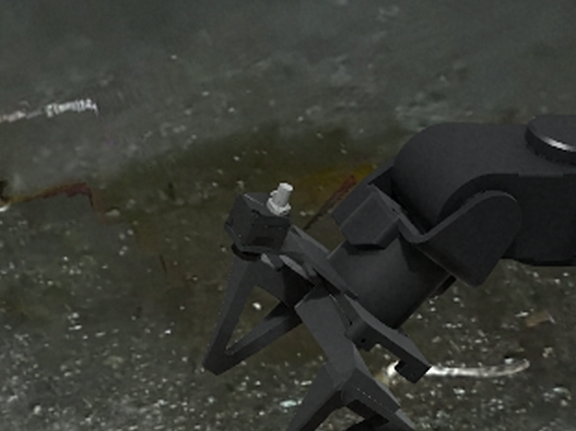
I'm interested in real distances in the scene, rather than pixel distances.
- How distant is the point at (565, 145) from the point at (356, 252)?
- Around 130 mm
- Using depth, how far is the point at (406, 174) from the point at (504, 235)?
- Around 65 mm
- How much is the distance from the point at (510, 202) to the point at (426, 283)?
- Around 66 mm
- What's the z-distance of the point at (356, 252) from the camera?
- Around 1074 mm
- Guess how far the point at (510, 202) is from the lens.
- Around 1054 mm
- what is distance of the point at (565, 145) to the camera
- Around 1075 mm
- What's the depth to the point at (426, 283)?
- Around 1074 mm
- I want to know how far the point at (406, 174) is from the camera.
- Around 1081 mm
